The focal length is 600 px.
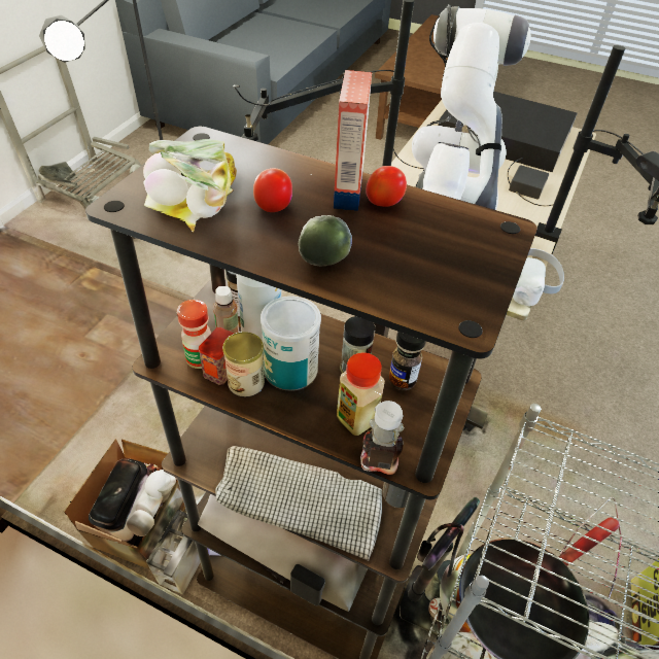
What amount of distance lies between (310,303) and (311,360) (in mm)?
102

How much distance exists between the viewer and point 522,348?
2588 millimetres

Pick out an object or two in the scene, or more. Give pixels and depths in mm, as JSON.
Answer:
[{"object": "canister", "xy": [286, 366], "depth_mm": 1036}, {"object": "checked cloth", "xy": [280, 500], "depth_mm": 1302}, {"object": "seasoning bottle", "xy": [359, 399], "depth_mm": 948}, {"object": "red tomato", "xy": [384, 192], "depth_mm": 863}]

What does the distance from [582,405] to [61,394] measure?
2.090m

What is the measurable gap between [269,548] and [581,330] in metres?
1.827

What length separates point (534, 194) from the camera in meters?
2.155

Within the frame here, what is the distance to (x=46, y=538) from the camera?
199.4 centimetres

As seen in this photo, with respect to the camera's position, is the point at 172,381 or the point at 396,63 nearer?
the point at 172,381

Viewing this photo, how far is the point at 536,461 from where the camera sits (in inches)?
87.20

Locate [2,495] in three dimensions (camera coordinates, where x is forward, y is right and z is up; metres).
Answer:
(2.100, -1.152, -0.586)

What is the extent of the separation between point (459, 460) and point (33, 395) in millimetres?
1689

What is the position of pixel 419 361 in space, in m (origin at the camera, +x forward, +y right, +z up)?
(1.052, 0.159, -0.057)

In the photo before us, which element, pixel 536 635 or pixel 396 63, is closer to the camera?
pixel 536 635

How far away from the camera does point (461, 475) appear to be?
85.50 inches

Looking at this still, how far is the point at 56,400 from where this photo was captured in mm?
2371

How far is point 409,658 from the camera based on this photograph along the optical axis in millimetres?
1769

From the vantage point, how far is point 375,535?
1254 mm

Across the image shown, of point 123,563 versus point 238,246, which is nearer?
point 238,246
